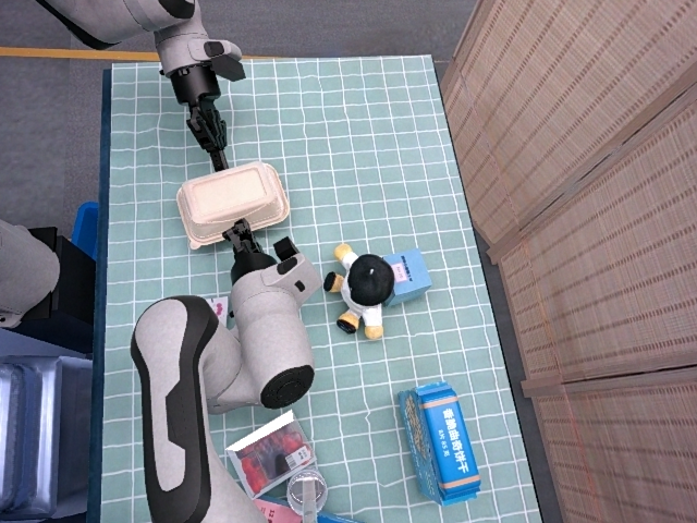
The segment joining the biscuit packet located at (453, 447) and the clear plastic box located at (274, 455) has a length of 261 mm.
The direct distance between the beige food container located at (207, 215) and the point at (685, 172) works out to 890 mm.
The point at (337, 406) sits 798 mm from the camera.
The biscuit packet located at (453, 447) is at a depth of 631 mm.
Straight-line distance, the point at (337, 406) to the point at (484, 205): 1054 mm.
